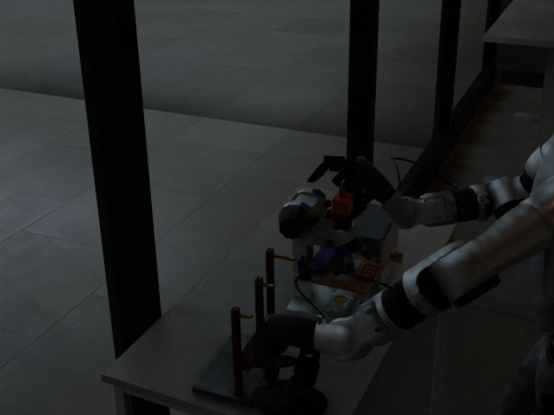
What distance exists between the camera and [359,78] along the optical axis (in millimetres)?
2505

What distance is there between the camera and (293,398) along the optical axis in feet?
3.589

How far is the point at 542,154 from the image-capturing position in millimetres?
1267

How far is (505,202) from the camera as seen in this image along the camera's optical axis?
1.317 meters

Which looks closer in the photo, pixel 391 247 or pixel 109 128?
pixel 109 128

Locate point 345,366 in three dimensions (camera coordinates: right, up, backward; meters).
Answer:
(0.110, -0.257, -1.251)

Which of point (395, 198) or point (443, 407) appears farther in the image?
point (443, 407)

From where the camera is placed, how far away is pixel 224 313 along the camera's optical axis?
4.564ft

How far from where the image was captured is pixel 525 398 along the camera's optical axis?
4.481 ft

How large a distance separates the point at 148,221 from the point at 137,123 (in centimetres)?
18.8

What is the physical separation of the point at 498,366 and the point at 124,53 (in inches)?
66.80

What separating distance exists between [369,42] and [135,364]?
4.954 feet

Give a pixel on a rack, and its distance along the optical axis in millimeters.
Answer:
[223,378], 1209 millimeters

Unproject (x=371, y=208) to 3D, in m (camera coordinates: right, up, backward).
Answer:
(0.186, -0.002, -1.508)

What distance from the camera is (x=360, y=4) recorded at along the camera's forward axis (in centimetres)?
239.8

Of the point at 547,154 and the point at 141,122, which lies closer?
the point at 547,154

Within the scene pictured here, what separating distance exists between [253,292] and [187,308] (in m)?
0.130

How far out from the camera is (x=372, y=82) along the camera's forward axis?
2.504 meters
